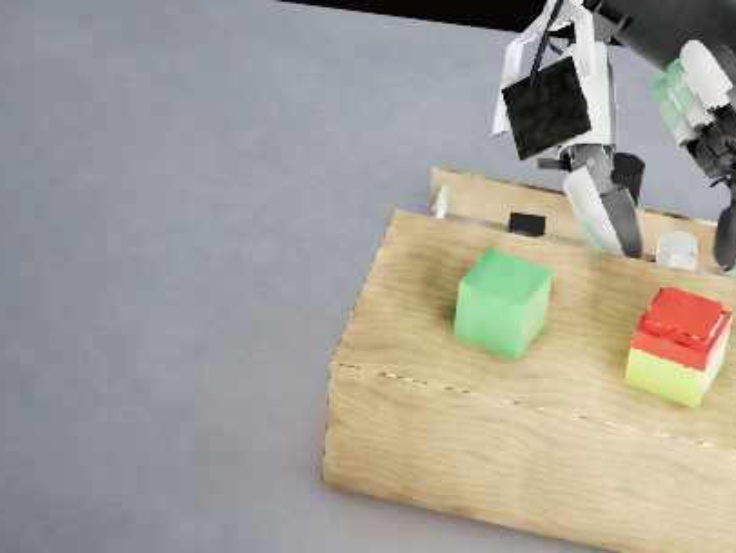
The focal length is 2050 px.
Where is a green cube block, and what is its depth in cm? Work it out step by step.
Location: (513, 288)
Edges: (483, 349), (519, 258)
Size in the image = sqrt((519 - 483)**2 + (349 - 258)**2) = 98 px
Real size ~ 4.1 cm
Distance from the camera = focal length * real size / size in the image = 2050 * 4.1 / 98 = 85.8 cm
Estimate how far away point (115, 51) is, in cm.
114.4
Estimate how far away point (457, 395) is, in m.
0.839
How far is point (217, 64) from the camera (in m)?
1.141
